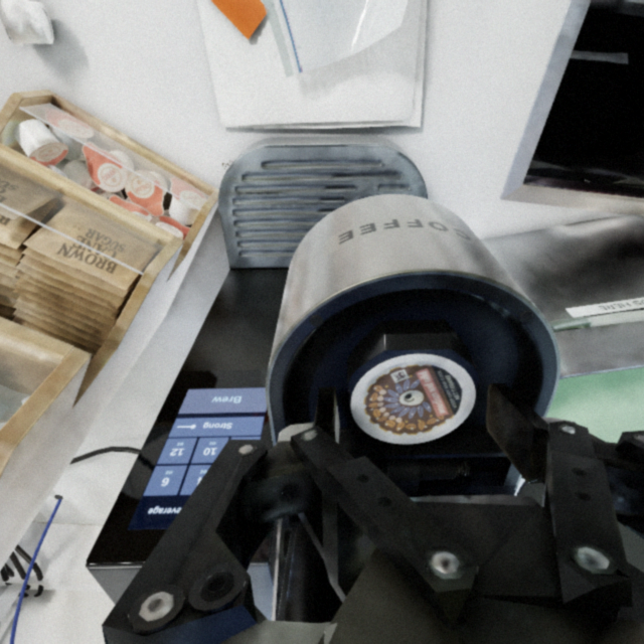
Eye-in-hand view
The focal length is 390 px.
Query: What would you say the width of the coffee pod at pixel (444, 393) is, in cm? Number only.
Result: 5
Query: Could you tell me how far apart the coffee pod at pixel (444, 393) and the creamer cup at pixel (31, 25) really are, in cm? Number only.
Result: 41
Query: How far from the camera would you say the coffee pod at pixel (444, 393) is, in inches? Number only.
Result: 6
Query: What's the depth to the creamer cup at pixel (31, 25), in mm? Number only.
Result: 301
